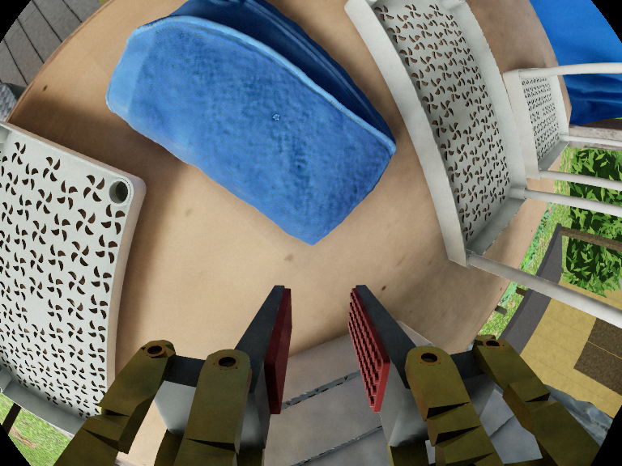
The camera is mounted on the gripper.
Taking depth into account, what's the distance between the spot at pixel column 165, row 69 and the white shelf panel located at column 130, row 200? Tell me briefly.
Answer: Straight line: 2.8 inches.
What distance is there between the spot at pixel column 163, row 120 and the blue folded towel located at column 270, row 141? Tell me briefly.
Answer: Looks like 2.4 inches.
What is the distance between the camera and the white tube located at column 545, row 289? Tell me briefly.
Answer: 5.4 inches from the camera.
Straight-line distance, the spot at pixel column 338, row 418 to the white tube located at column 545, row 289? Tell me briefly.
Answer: Around 7.4 inches.
